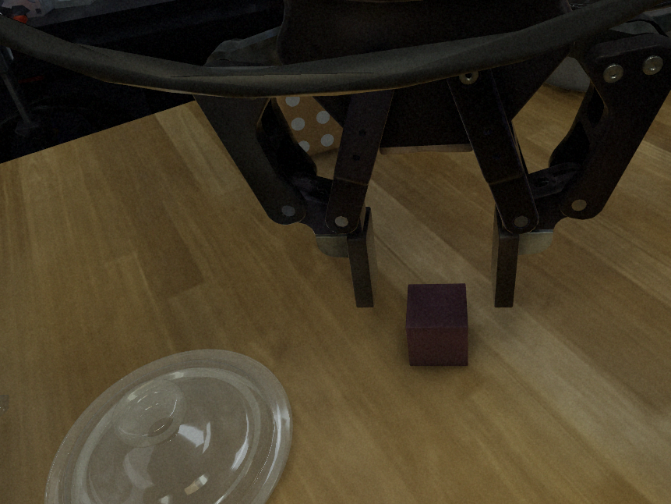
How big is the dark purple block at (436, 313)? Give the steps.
Physical span ≈ 3.5 cm
Edge pixels: (436, 284), (436, 365)
Apparent span = 365 − 284 = 81 px
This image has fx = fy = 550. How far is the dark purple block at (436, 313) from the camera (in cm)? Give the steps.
Depth = focal length × physical span / apparent span = 550 × 3.5 / 81 = 23.8 cm
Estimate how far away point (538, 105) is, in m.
0.41
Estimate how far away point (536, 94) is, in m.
0.42
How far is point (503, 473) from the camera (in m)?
0.20
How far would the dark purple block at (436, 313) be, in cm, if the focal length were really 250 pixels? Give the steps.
Depth = focal length × physical span / apparent span = 250 × 3.5 / 81 = 10.8 cm
